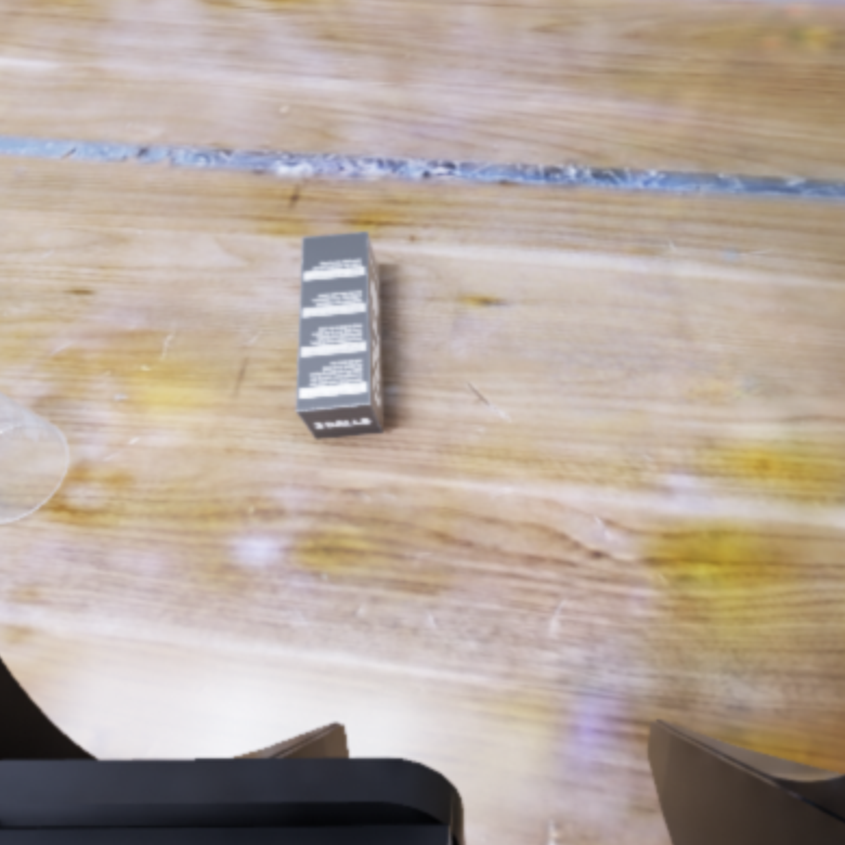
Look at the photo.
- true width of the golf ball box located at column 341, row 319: 2.0 inches
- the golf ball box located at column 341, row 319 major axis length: 5.3 inches
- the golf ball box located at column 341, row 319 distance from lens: 14.8 inches
